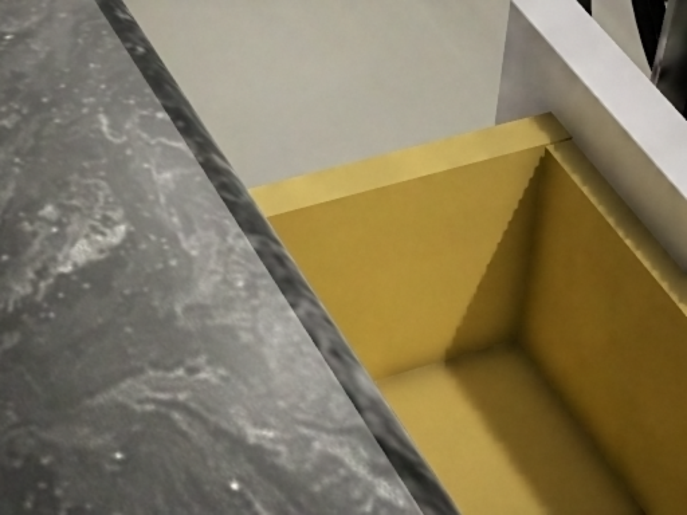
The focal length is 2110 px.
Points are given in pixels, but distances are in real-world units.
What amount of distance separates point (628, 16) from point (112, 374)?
66.17 inches

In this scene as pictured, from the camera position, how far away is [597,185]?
0.61 metres

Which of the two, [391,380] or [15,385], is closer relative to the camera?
[15,385]

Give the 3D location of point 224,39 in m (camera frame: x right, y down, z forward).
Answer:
(-0.113, -0.207, 2.003)

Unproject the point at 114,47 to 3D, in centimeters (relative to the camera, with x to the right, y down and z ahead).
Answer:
(-5.7, -5.2, 52.3)

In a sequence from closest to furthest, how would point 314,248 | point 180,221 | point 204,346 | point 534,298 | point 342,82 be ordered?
point 204,346
point 180,221
point 314,248
point 534,298
point 342,82

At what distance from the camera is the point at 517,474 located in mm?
630

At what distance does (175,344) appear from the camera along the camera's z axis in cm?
44.6

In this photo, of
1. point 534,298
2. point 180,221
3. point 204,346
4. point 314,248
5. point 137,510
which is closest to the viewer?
point 137,510

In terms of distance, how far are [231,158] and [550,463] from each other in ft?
4.12

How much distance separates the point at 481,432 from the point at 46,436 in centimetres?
24.1

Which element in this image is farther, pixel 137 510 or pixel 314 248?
pixel 314 248

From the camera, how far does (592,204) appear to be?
0.60 m

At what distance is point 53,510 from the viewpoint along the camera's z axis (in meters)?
0.41

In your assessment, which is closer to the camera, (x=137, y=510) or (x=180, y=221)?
(x=137, y=510)

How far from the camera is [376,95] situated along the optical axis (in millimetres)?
1950

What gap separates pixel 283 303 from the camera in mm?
457

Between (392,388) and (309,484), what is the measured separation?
0.24 metres

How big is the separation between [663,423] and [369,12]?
1480 millimetres

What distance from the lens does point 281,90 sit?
194.8cm

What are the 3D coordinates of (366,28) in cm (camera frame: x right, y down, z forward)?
(2.3, -22.0, 202.8)

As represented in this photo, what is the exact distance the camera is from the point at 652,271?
0.58m

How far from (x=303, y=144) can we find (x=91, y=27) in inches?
53.68
